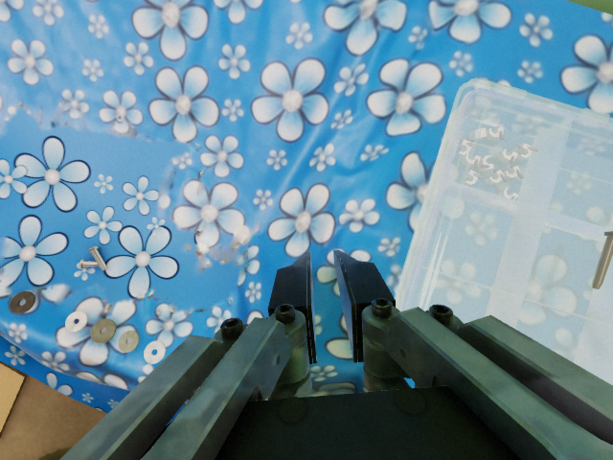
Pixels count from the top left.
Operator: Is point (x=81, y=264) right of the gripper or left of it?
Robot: Left!
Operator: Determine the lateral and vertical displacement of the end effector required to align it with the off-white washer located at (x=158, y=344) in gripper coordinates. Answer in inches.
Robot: Move 5.2 in to the left and 4.1 in down.
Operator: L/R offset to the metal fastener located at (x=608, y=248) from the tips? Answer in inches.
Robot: 6.7 in to the right, more or less.
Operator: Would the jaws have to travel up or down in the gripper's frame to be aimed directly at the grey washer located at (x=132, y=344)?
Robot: For pointing at the grey washer located at (x=132, y=344), the required vertical shift in the gripper frame is down.
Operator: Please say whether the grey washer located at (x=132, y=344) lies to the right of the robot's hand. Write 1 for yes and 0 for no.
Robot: 0
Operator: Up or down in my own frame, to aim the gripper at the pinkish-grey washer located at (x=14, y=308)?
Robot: In the end effector's frame, the vertical direction toward the pinkish-grey washer located at (x=14, y=308) is down.
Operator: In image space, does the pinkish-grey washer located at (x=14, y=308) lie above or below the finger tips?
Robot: In the photo, the pinkish-grey washer located at (x=14, y=308) is below the finger tips.
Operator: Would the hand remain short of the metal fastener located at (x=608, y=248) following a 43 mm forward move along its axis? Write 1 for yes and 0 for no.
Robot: 0
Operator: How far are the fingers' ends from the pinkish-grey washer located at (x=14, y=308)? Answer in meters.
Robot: About 0.278 m.
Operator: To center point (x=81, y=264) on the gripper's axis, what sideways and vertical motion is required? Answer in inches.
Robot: The alignment correction needed for point (x=81, y=264) in the gripper's frame is 8.2 in to the left and 1.9 in down.
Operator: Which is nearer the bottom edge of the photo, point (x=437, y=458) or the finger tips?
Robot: Point (x=437, y=458) is nearer the bottom of the photo than the finger tips.
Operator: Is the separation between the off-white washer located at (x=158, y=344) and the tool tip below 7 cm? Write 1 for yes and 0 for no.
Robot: 0
